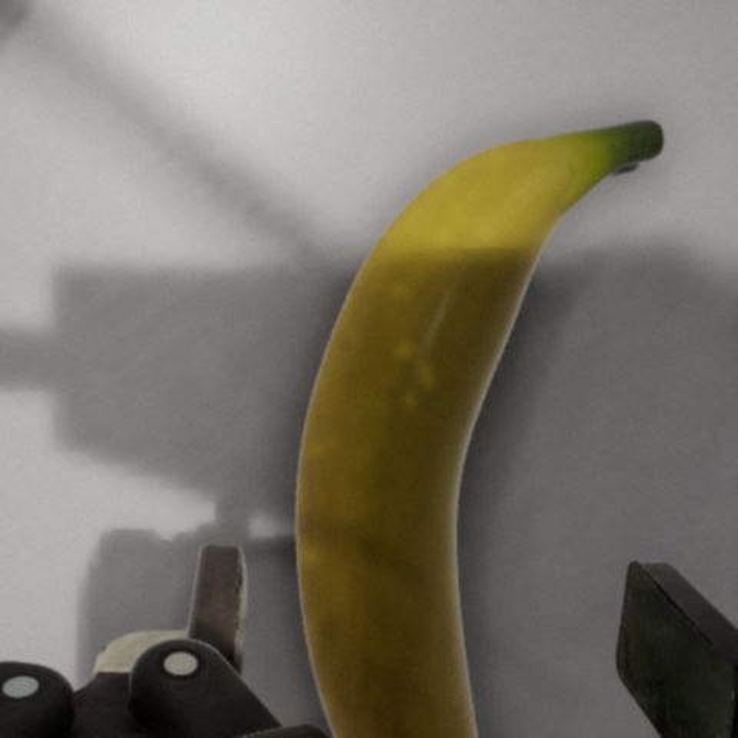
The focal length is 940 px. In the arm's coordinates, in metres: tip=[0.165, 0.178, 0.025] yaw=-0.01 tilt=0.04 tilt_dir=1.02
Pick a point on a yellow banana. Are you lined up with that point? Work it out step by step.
Yellow banana: pixel (429, 386)
Spot straight below the gripper: (402, 540)
Offset right in the picture ≈ 0.003 m
Offset up in the picture ≈ 0.032 m
Picture right, in the arm's axes = (cos(yaw), sin(yaw)) = (cos(-0.01), sin(-0.01)) = (1.000, -0.010)
Picture up, in the arm's axes = (-sin(yaw), cos(yaw)) = (0.010, 1.000)
Move = offset right × picture right + offset up × picture up = 0.003 × (1.000, -0.010) + 0.032 × (0.010, 1.000) = (0.003, 0.032) m
New position = tip + move = (0.165, 0.178) + (0.003, 0.032) = (0.168, 0.210) m
Length of the move = √(0.003² + 0.032²) = 0.032 m
Lined up (within 0.02 m)? 0.032 ≥ 0.02, so no
